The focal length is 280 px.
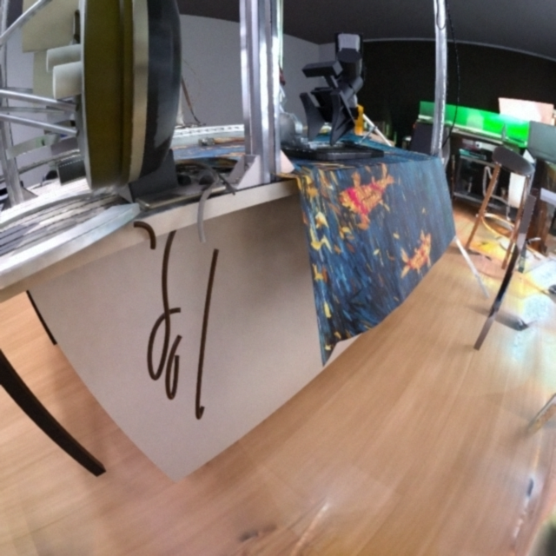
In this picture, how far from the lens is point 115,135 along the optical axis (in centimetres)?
17.0

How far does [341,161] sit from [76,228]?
43.9cm

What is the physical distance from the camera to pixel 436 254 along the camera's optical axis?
0.663 m

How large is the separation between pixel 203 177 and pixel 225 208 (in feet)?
0.130

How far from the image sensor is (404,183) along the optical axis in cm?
53.6

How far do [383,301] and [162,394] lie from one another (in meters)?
0.407

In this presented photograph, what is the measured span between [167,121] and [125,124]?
36mm

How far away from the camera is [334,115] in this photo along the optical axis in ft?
1.727

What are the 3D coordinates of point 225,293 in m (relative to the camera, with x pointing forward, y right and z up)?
(0.422, -0.080, -0.023)

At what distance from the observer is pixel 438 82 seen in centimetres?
64.4

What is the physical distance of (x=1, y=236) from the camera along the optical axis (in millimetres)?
213

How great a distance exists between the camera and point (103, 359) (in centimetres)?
30.4

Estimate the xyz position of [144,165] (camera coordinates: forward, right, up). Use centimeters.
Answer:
(21.6, -11.8, 10.0)

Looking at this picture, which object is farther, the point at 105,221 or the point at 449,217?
the point at 449,217

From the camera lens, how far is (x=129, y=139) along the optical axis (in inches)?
7.01

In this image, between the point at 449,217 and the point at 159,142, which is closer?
the point at 159,142

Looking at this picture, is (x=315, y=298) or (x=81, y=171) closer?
(x=81, y=171)
